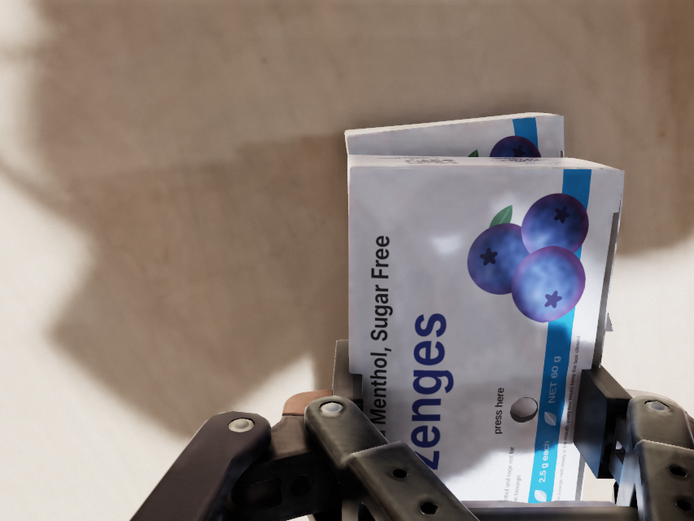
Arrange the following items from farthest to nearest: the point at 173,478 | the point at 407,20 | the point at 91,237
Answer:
the point at 91,237 → the point at 407,20 → the point at 173,478

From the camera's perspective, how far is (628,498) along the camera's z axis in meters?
0.100

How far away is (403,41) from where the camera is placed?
180mm

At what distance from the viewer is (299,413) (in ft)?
0.414

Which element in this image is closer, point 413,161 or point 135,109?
point 413,161

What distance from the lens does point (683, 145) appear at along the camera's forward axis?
188 mm

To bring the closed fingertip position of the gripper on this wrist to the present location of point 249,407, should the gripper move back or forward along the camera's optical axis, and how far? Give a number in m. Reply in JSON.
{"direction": "forward", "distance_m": 0.051}

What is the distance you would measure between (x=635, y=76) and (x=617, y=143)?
0.074 feet

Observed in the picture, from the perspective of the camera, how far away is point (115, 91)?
0.611 feet

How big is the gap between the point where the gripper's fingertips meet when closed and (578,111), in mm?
96

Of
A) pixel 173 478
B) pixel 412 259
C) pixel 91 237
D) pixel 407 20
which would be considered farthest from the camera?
pixel 91 237

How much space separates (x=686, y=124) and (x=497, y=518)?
0.528 feet

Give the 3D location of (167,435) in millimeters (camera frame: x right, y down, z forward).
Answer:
(-72, 70, 223)

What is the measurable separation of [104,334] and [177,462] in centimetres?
12.7

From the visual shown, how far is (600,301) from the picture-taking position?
0.139 meters

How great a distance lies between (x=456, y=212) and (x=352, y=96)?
0.254 ft

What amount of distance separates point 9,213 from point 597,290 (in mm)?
194

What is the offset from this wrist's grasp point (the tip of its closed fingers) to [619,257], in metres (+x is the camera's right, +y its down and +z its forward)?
(0.068, -0.032, 0.031)

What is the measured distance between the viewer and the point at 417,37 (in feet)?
0.589

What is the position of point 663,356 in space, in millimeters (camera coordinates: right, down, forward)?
(124, 37, 210)

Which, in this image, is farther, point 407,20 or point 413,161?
point 407,20

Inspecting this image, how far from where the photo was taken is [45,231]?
20.0cm

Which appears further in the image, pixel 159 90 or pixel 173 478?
pixel 159 90

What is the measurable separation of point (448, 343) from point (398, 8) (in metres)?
0.111

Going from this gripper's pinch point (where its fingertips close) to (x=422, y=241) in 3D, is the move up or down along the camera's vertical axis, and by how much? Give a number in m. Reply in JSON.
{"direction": "up", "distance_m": 0.036}

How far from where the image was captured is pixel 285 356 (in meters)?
0.213

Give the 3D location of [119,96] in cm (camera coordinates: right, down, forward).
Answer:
(-7.6, -5.5, 18.7)
